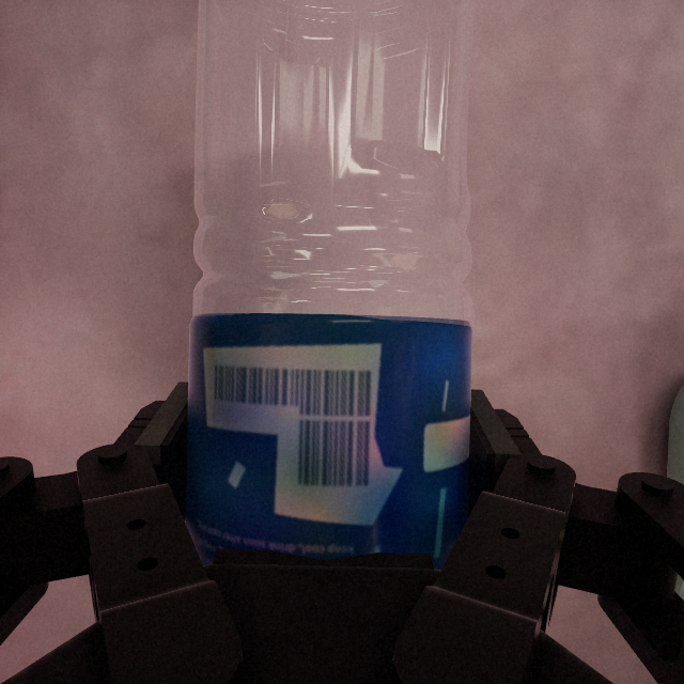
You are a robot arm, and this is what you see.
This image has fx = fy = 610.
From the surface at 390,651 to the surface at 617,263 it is 208 millimeters.
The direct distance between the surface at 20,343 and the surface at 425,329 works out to 193 millimeters.
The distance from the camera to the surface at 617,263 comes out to 239 millimeters.
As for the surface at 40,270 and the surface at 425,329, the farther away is the surface at 40,270.
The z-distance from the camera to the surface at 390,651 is 70 millimeters.
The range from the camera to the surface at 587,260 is 239 millimeters.
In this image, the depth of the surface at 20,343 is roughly 243 millimeters.
